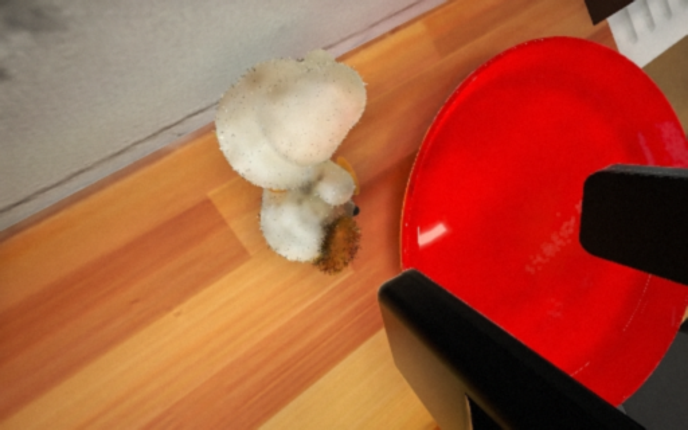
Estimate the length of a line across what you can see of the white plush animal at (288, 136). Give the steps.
Actual size ≈ 5.6 cm
Edges: (286, 259), (290, 59)
Size in the image = √((290 - 286)² + (259 - 59)²) = 200 px
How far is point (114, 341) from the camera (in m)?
0.097
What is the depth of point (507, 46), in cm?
13.8
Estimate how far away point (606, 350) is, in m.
0.156
